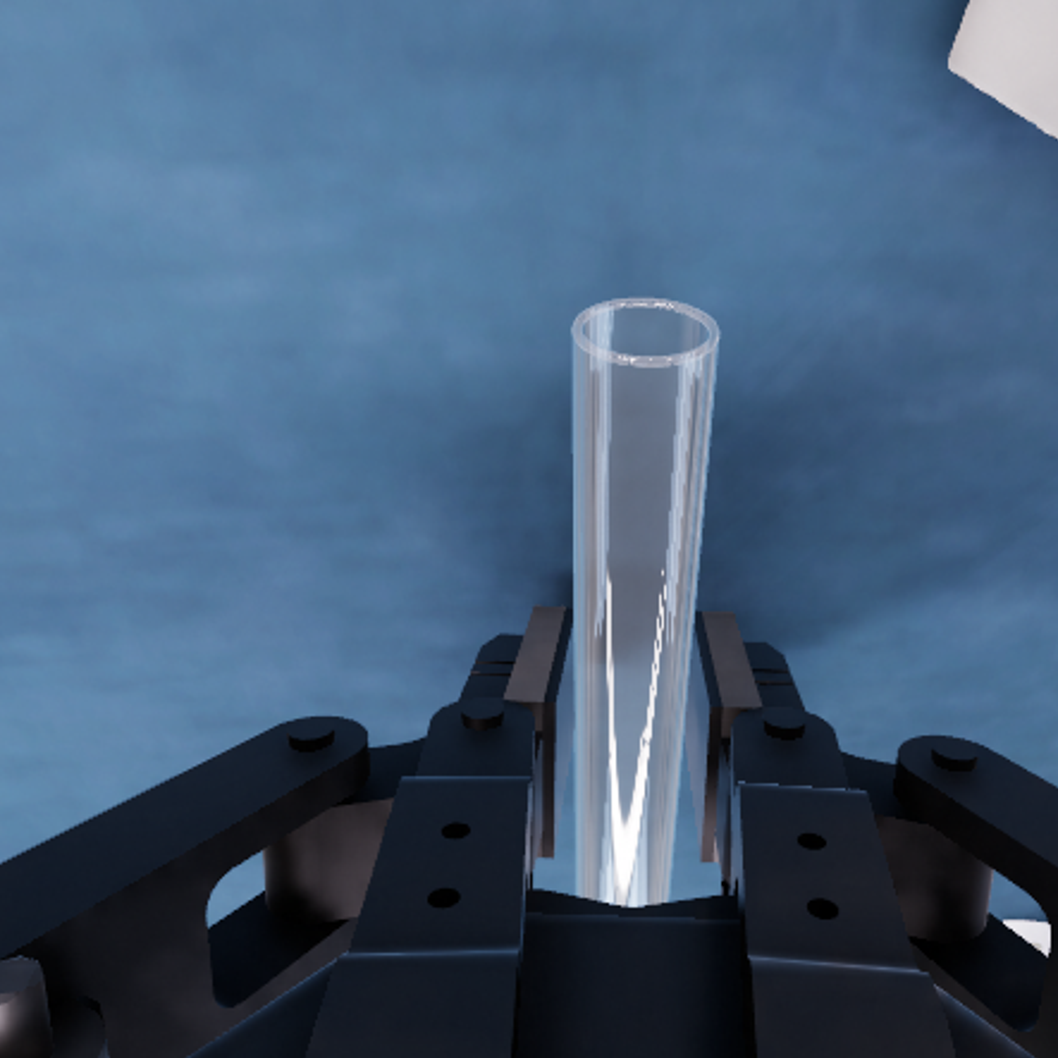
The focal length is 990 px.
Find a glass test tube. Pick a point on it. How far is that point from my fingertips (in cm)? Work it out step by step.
Where the fingertips would meet: pixel (631, 684), depth ≈ 15.4 cm
Glass test tube: pixel (626, 724), depth ≈ 15.1 cm
Ahead = object depth - fingertip depth = 15.1 - 15.4 = -0.3 cm
Right of the fingertips ≈ -0.1 cm
Down from the fingertips ≈ 0.6 cm
Distance = √(ahead² + right² + down²) = √((-0.3)² + (-0.1)² + 0.6²) = 0.7 cm
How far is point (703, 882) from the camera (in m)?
0.210
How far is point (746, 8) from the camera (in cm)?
11.5
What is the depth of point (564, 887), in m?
0.209
